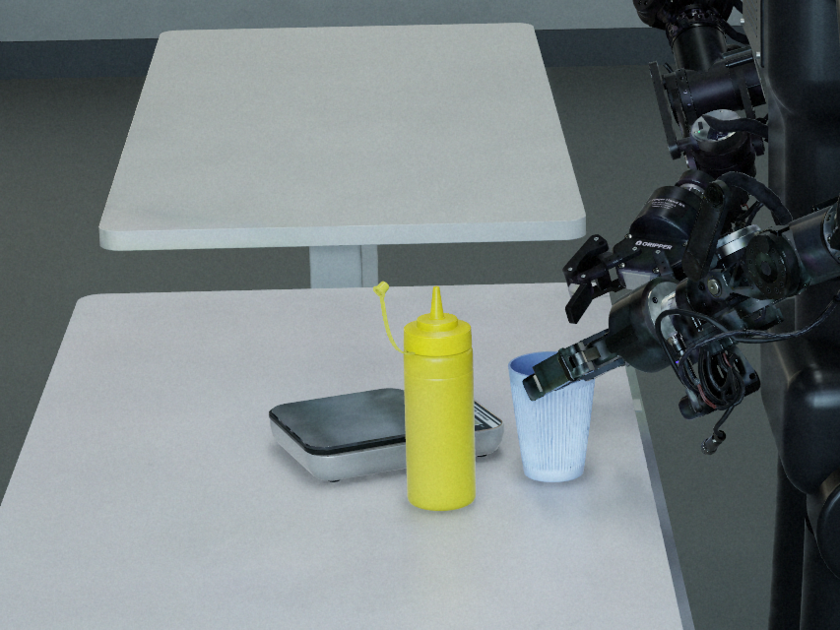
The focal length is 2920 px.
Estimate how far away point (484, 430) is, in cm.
275.7
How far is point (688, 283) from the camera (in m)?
2.539
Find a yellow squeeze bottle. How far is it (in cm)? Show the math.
Location: (448, 401)
Edge pixels: (438, 357), (442, 510)
Size in pixels = √((442 − 438)² + (510 − 357)²) = 153 px
Actual size ≈ 14.5 cm
Distance from the camera = focal length × actual size / size in pixels = 2920 × 14.5 / 153 = 276.7 cm
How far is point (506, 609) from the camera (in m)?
2.425
